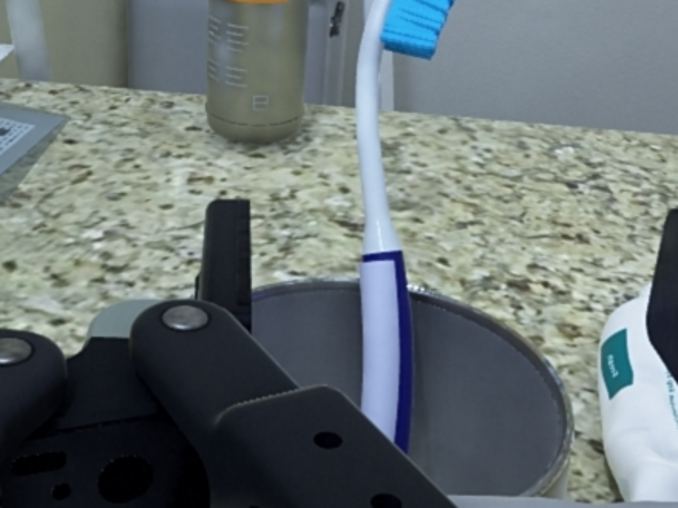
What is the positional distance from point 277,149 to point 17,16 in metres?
0.19

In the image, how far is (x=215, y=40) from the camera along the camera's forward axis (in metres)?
0.56

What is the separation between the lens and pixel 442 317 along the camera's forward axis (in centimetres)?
25.4

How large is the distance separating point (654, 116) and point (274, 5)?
4.604 feet

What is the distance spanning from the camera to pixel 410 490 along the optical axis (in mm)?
90

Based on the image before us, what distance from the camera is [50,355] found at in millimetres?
112

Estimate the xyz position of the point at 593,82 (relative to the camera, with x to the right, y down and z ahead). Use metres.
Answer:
(0.404, -0.275, 1.813)

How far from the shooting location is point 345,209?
52.1 centimetres

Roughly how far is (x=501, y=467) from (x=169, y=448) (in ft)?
0.50

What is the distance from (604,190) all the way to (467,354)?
324mm

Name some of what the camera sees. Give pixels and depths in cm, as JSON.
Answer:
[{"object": "toothbrush", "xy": [410, 11], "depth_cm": 24.8}]

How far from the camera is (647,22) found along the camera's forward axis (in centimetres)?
175.9

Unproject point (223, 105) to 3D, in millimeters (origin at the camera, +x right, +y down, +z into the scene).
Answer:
(-60, -76, 569)

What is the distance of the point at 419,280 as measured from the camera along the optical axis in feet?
1.54

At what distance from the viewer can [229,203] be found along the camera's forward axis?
0.515 ft
